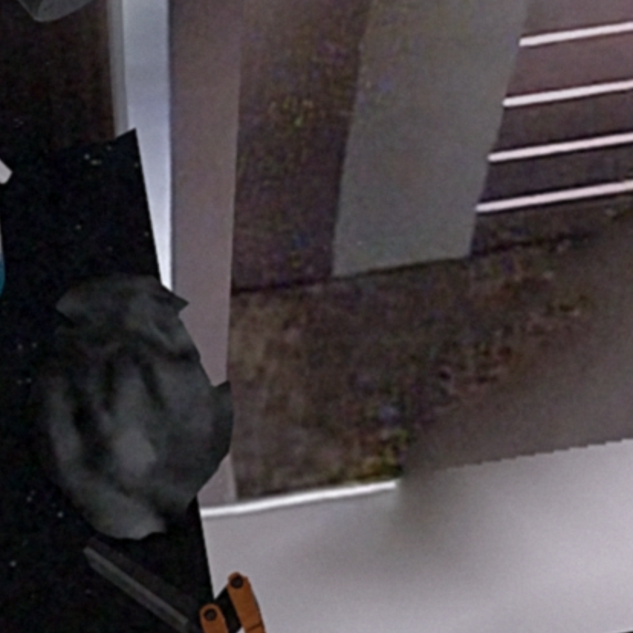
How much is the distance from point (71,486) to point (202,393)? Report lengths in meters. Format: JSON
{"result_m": 0.09}
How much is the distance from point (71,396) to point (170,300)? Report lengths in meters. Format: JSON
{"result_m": 0.08}
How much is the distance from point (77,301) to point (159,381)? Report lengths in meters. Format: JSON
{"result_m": 0.07}
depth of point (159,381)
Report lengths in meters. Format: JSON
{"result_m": 1.38}
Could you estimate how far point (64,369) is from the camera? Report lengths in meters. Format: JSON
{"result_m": 1.39}
